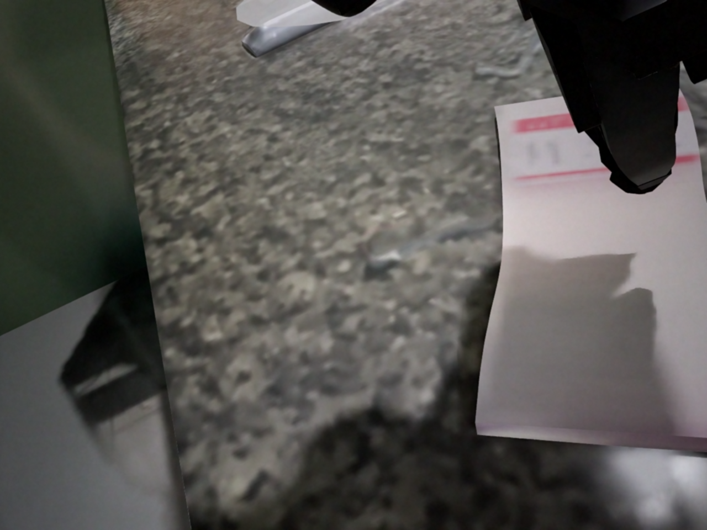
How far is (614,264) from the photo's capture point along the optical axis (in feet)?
0.858

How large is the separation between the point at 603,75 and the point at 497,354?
11.7 cm

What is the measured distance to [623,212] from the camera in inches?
11.10

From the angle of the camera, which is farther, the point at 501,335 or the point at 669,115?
the point at 501,335

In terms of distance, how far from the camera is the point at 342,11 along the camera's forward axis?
17.7 centimetres

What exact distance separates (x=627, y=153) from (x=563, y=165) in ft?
0.418

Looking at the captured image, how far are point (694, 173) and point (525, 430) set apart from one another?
156 mm

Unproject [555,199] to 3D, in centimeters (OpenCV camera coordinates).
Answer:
(10.1, -3.3, 30.2)

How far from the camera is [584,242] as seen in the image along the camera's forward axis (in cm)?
27.6

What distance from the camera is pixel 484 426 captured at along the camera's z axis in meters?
0.229

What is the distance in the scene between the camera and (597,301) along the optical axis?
0.812 feet

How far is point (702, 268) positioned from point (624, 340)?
0.164ft

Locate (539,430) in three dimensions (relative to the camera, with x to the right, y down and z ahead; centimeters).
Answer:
(6.8, 6.0, 22.1)

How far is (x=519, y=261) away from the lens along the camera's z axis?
0.916ft

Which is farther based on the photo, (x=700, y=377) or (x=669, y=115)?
(x=700, y=377)

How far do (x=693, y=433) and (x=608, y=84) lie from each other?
0.120 m

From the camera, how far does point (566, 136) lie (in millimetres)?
326

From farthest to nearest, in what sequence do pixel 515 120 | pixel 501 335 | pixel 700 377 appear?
pixel 515 120, pixel 501 335, pixel 700 377

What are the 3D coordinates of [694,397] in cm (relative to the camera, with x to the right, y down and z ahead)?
(11.8, 4.6, 21.0)

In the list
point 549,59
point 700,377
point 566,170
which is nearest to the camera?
point 549,59

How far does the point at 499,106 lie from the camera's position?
1.209ft

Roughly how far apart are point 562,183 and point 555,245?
44 millimetres
